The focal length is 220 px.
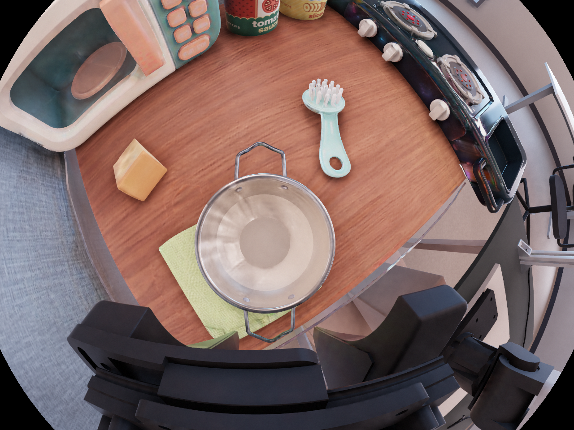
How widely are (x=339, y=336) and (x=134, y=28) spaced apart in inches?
9.81

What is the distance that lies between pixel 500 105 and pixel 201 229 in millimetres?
432

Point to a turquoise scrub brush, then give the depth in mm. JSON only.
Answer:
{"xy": [329, 103], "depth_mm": 177}

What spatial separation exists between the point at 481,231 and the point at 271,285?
1.582 m

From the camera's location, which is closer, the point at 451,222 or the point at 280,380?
the point at 280,380

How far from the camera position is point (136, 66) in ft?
0.477

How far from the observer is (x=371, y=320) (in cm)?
64.0

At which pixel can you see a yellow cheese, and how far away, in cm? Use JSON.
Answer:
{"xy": [145, 170], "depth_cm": 15.3}

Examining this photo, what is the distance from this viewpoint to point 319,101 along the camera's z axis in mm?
176

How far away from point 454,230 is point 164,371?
1404mm

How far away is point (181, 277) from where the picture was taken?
165 mm

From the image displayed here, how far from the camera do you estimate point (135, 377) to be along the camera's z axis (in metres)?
0.034

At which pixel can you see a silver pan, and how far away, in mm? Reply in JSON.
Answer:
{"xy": [246, 227], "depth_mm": 173}

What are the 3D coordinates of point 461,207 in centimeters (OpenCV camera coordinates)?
(106.0, -4.8, 103.3)

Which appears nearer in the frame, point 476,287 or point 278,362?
point 278,362

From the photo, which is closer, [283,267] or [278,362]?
[278,362]

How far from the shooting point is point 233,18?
0.553 feet

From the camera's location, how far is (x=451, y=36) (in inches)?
7.53

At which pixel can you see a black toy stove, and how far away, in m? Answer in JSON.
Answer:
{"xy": [419, 46], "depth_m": 0.174}

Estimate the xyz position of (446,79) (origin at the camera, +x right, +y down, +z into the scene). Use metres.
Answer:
(0.194, -0.165, 0.178)

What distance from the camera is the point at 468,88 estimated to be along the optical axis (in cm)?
17.8
